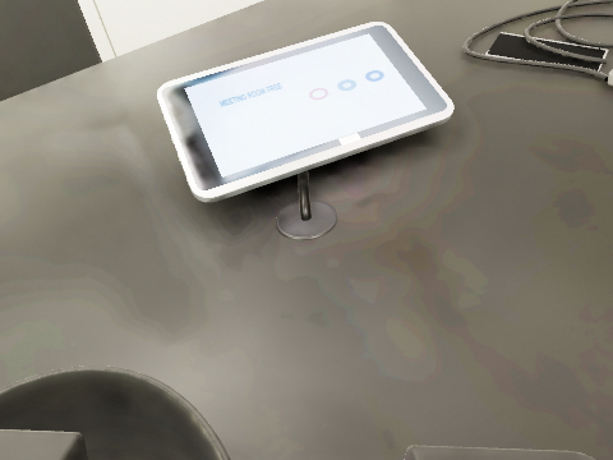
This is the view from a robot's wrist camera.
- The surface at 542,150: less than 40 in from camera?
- yes
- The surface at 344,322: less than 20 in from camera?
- yes
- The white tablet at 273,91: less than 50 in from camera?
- yes
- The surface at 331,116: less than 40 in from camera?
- yes
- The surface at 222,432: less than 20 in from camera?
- yes
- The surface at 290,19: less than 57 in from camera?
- yes
